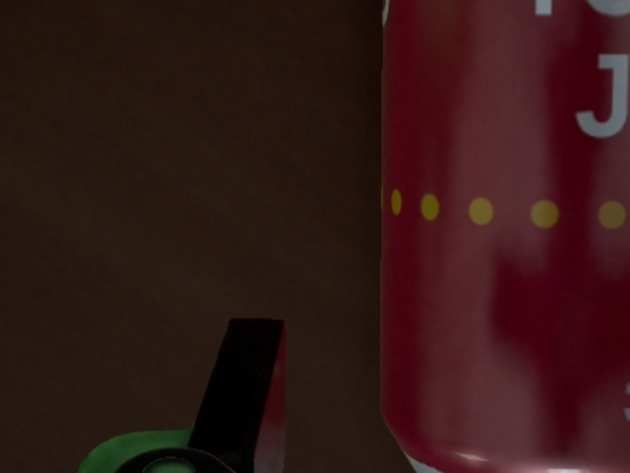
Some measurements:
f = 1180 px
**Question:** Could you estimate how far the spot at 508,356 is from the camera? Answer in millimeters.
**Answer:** 186mm

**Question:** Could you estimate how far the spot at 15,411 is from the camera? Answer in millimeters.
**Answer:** 259mm

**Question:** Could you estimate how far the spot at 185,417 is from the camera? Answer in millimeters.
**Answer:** 257mm

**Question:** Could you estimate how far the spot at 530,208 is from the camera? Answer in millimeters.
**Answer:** 182mm

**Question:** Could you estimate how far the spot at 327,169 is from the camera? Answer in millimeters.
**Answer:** 247mm

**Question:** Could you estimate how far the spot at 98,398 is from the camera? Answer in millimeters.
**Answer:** 258mm

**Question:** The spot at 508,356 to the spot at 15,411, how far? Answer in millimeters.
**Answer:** 122mm

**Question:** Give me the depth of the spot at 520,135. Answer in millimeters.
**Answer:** 181mm

